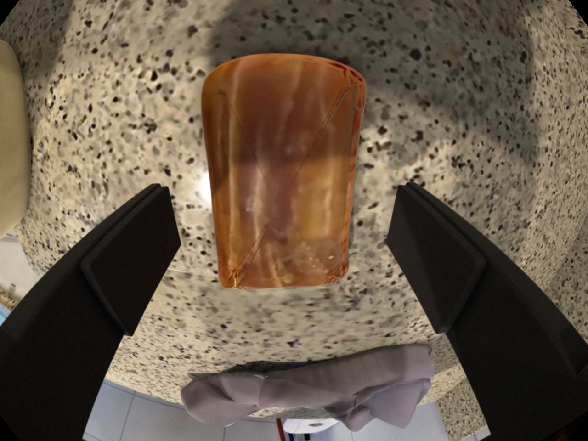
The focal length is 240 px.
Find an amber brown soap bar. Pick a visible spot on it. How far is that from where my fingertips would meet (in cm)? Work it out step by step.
Where the fingertips would meet: pixel (282, 215), depth ≈ 7.6 cm
Amber brown soap bar: pixel (278, 231), depth ≈ 9.5 cm
Ahead = object depth − fingertip depth = 9.5 − 7.6 = 1.9 cm
Right of the fingertips ≈ -0.3 cm
Down from the fingertips ≈ 0.6 cm
Straight-line distance = √(ahead² + right² + down²) = √(1.9² + (-0.3)² + 0.6²) = 2.0 cm
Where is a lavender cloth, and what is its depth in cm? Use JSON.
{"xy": [330, 383], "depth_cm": 17.5}
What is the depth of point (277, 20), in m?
0.079
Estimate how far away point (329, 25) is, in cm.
8.1
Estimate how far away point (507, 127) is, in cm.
10.0
